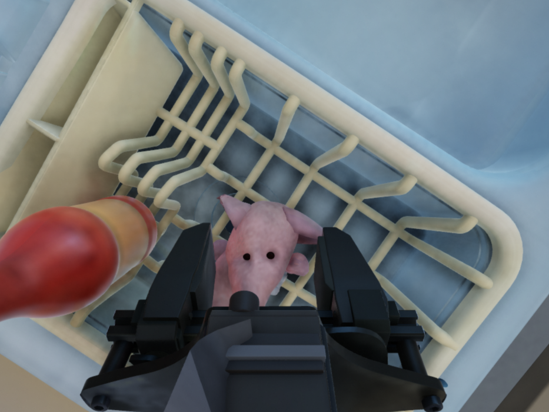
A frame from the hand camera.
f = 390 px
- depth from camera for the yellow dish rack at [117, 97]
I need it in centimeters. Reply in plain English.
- The yellow dish rack at [117, 97] appears at a camera distance of 15.1 centimeters.
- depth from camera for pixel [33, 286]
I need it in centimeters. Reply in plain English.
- Pixel [33, 286] appears at a camera distance of 9.4 centimeters.
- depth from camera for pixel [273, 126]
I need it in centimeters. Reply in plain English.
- Pixel [273, 126] appears at a camera distance of 19.7 centimeters.
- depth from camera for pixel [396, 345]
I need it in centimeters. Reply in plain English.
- Pixel [396, 345] appears at a camera distance of 12.5 centimeters.
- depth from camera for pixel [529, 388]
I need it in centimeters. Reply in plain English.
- Pixel [529, 388] appears at a camera distance of 28.1 centimeters.
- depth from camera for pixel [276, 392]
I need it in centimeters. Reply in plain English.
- Pixel [276, 392] appears at a camera distance of 6.8 centimeters.
